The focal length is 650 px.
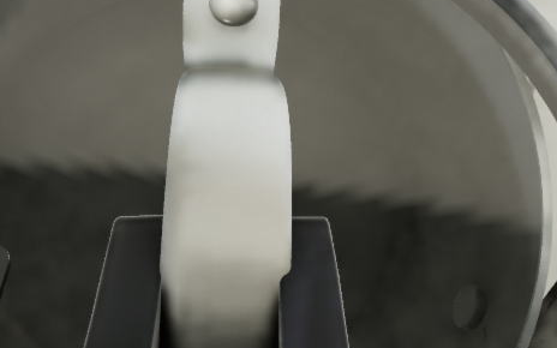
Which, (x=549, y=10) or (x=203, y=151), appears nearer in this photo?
(x=203, y=151)

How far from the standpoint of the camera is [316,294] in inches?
2.97

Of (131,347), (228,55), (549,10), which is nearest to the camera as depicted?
(131,347)

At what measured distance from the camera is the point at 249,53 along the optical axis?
113 millimetres

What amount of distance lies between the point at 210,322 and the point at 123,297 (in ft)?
0.04

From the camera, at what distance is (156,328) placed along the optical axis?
0.236 ft

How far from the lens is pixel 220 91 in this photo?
3.43 inches

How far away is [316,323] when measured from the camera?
0.237ft

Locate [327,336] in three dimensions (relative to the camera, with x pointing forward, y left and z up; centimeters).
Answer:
(7.1, -0.5, -1.8)

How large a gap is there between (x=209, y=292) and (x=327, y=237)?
0.02 m

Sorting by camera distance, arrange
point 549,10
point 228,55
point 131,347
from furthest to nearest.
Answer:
1. point 549,10
2. point 228,55
3. point 131,347

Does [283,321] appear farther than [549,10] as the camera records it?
No

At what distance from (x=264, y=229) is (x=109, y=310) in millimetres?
20

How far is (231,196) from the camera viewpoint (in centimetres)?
7.8

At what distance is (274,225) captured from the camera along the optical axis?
0.256 ft

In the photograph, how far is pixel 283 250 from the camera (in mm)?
78

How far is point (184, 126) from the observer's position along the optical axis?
3.23 inches

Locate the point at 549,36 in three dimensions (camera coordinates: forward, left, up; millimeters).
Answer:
(129, -52, 26)

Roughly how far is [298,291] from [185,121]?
2.6 centimetres

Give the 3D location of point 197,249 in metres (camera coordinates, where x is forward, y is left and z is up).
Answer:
(0.076, 0.010, -0.009)

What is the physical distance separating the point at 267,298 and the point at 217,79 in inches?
1.25

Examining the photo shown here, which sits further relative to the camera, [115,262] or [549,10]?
[549,10]
